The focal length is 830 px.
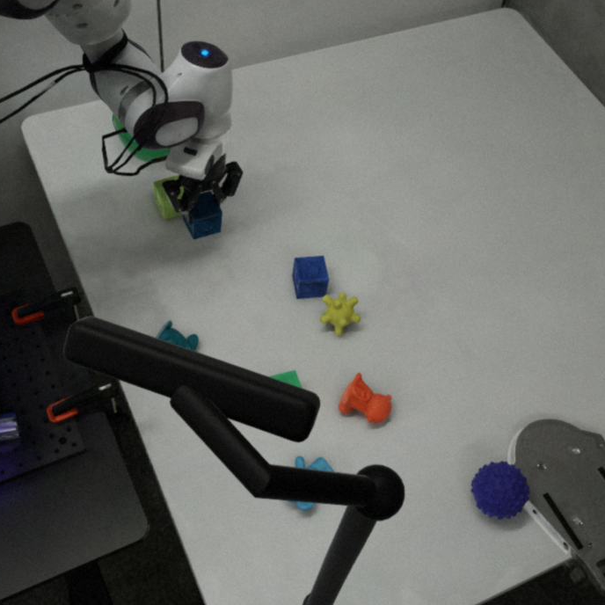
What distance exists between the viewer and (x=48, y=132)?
5.524ft

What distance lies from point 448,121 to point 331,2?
363mm

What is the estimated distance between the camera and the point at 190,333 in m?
1.45

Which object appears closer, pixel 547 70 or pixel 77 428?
pixel 77 428

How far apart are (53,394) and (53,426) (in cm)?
5.2

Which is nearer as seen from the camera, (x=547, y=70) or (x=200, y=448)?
(x=200, y=448)

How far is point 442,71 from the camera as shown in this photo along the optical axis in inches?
74.94

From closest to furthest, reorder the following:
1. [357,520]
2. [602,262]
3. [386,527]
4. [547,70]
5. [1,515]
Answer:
[357,520]
[1,515]
[386,527]
[602,262]
[547,70]

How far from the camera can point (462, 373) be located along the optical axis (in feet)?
4.76

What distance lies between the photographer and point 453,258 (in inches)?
62.78

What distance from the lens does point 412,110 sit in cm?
182.1

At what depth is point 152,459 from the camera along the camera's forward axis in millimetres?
1308

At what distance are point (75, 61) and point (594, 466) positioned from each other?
1221mm

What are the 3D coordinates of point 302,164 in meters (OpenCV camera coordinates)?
(0.001, -0.282, 1.699)

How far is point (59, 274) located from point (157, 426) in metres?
0.94

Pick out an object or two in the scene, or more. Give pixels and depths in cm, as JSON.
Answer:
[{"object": "orange toy", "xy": [365, 397], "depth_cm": 136.5}, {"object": "bright blue block", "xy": [305, 271], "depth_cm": 148.1}, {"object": "blue-purple ball", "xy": [509, 486], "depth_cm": 124.8}, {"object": "yellow spiky toy", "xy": [338, 309], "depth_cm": 143.6}]

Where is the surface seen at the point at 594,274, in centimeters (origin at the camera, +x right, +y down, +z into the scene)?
(55.9, -5.3, 160.5)

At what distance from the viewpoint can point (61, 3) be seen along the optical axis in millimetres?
958
